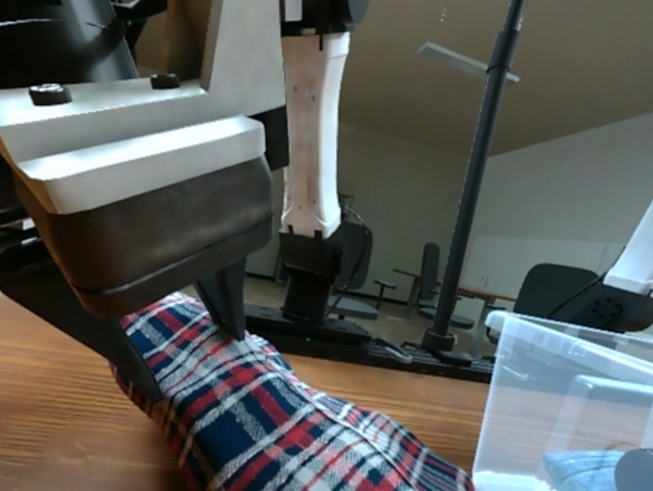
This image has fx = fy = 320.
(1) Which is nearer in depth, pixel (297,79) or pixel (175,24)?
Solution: Pixel (175,24)
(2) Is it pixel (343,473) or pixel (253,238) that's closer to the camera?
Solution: Pixel (253,238)
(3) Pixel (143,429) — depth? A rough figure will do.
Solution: 20 cm
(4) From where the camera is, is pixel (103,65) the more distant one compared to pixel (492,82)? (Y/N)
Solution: N
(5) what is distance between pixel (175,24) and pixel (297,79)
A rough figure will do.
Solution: 27 cm
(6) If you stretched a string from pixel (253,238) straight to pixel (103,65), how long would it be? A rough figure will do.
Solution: 9 cm
